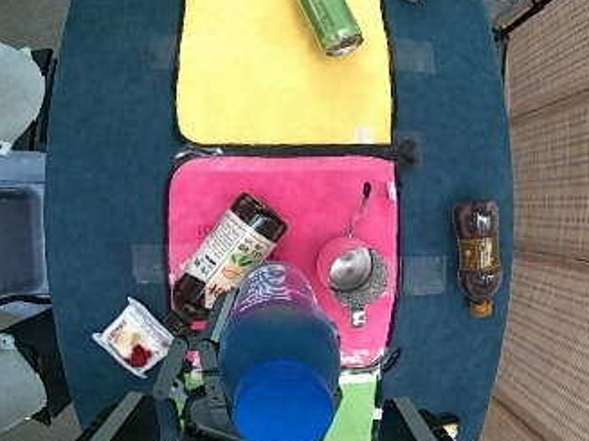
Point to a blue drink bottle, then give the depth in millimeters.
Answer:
(269,323), 147 millimeters

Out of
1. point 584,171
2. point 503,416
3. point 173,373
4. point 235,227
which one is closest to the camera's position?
point 173,373

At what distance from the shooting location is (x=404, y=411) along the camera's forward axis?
0.264 feet

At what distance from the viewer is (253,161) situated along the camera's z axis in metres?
0.40

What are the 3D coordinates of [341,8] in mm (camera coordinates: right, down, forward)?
(59, -254, 333)

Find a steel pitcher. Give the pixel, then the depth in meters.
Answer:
[355,269], 0.407 meters

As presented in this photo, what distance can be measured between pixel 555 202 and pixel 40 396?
1320 mm

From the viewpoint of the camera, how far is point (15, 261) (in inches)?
18.56

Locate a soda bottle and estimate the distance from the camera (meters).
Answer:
[478,240], 0.359 meters

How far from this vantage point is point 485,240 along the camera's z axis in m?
0.36

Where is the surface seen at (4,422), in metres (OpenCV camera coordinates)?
(-0.445, 0.332, 0.298)

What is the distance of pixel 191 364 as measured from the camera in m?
0.41

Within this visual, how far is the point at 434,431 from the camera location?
0.07 m

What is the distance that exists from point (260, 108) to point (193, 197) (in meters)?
0.14

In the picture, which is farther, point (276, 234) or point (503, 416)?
point (503, 416)

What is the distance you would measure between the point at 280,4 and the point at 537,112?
98.6cm

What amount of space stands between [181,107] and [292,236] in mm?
221

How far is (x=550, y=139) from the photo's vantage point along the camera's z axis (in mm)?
804

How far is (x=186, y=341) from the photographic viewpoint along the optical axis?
0.21 m

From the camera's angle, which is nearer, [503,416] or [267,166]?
[267,166]
